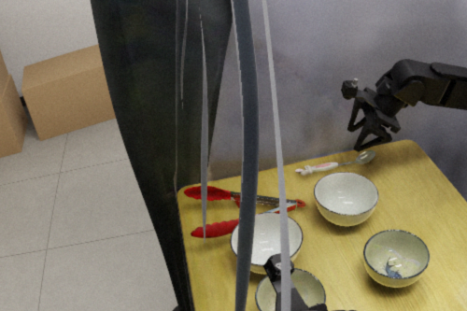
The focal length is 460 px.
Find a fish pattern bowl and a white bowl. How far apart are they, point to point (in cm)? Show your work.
Fish pattern bowl: at (393, 250), depth ≈ 76.7 cm
White bowl: at (334, 201), depth ≈ 90.4 cm
Gap across the image ≈ 11.2 cm
Depth gap = 90.4 − 76.7 = 13.7 cm
Total distance = √(gap across the image² + depth gap²) = √(11.2² + 13.7²) = 17.7 cm
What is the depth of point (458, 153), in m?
1.145
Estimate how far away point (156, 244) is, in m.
1.931
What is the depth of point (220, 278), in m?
0.808
